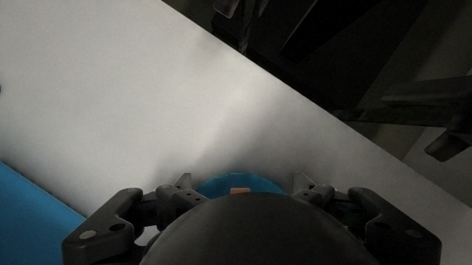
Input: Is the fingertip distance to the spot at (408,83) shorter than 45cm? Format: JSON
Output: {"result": true}
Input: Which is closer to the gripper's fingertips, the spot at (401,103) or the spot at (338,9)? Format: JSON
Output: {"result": "spot at (401,103)"}
